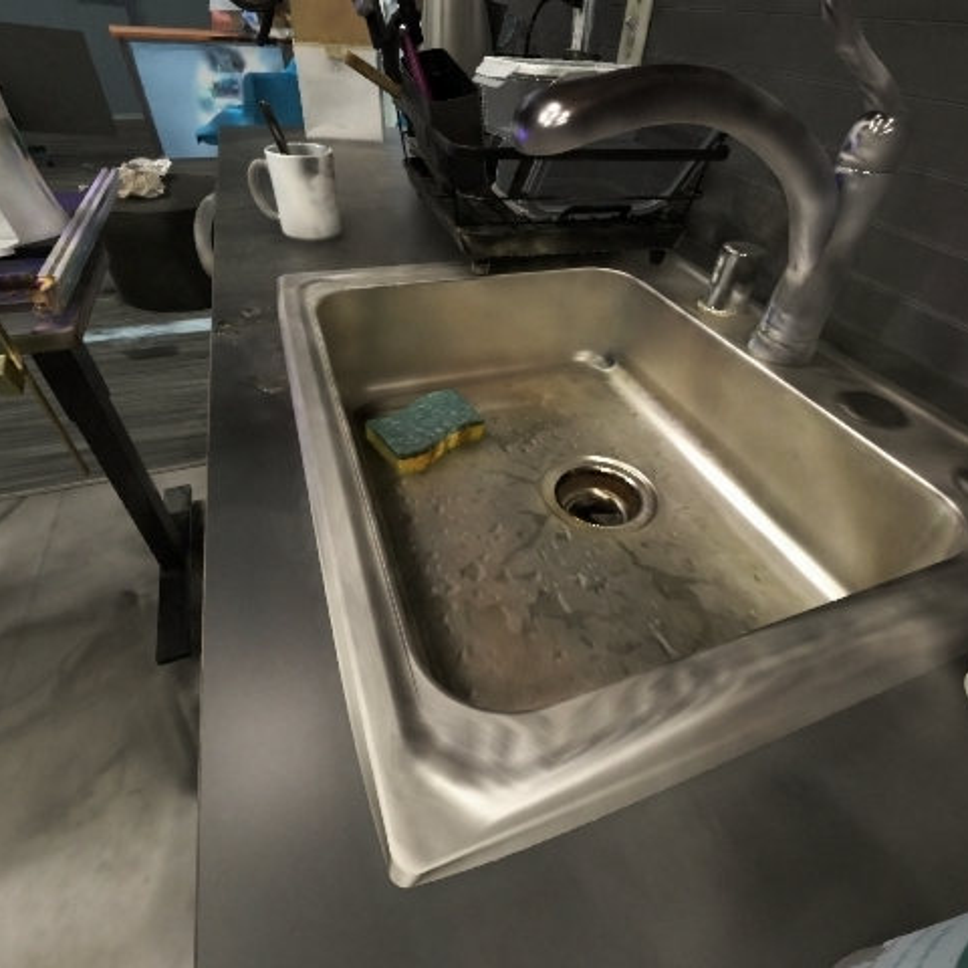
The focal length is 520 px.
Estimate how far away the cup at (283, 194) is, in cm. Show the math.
Physical span ~ 10.2 cm
Endpoints: (254, 198), (336, 188)
Apparent span = sqrt((336 - 254)**2 + (198 - 188)**2) = 83 px
Depth = focal length * physical span / apparent span = 520 * 10.2 / 83 = 63.9 cm
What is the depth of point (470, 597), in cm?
42.4
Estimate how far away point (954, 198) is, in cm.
44.5
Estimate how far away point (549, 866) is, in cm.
18.6
